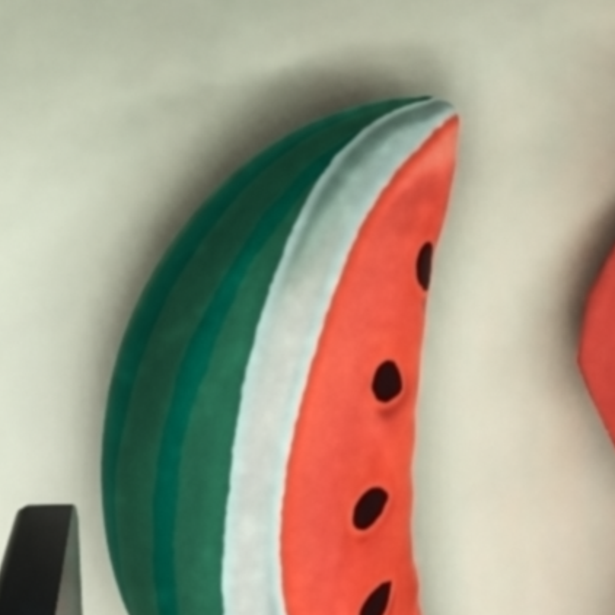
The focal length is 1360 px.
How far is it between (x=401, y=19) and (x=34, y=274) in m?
0.082

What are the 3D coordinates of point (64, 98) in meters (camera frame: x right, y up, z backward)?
(-0.044, 0.038, -0.246)

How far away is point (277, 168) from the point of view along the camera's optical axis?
0.739 feet

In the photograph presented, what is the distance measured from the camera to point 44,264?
0.830 ft

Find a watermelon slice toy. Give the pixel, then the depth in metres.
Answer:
[338, 251], 0.218 metres

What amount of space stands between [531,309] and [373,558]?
0.062 metres

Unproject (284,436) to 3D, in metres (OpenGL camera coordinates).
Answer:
(-0.004, -0.020, -0.217)

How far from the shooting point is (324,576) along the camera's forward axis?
226 millimetres

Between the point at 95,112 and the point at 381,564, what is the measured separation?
0.313ft

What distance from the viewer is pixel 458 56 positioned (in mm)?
252

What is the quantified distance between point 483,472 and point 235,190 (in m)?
0.084

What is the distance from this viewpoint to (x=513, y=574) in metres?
0.281

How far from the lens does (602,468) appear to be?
277 millimetres

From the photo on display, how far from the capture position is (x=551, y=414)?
0.893 ft

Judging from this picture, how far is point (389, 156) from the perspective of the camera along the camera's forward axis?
0.732 ft
